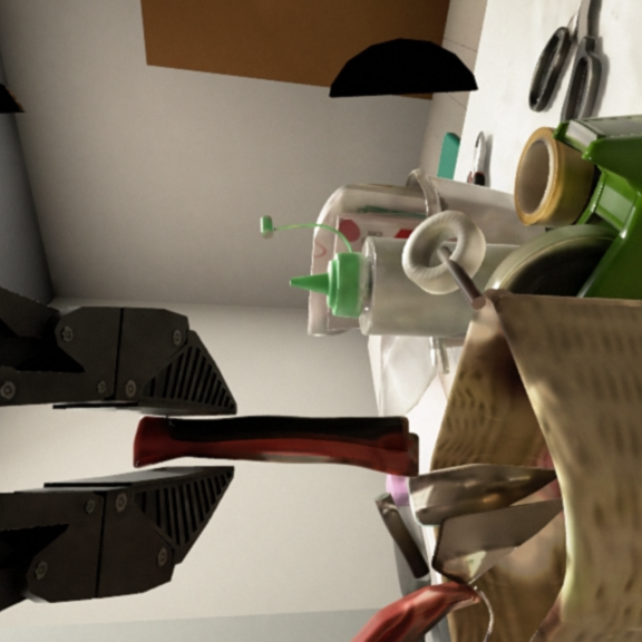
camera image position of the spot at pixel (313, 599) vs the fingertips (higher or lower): lower
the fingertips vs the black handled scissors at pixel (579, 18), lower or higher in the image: lower
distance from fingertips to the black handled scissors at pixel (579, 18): 44.3 centimetres
